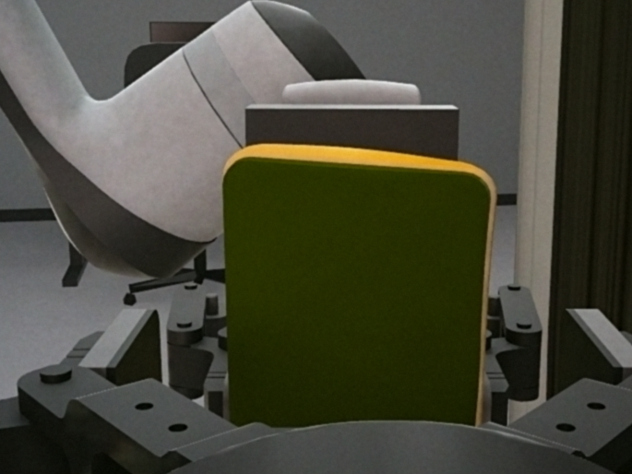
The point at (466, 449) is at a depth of 6.5 centimeters.
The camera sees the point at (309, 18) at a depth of 47.1 centimeters.
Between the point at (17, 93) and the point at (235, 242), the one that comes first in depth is the point at (235, 242).
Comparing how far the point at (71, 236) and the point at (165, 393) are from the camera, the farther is the point at (71, 236).
